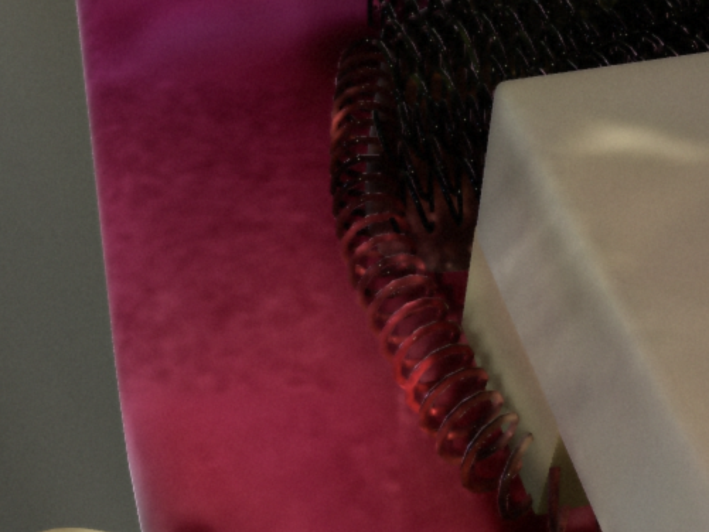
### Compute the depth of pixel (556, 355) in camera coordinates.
0.15 metres.

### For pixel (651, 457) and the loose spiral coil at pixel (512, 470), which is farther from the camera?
The loose spiral coil at pixel (512, 470).

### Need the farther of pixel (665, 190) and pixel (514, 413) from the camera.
Pixel (514, 413).

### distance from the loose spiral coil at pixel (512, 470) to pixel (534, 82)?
0.06 metres.

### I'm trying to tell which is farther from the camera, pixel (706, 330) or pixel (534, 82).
Pixel (534, 82).

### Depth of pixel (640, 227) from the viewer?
0.14 metres.

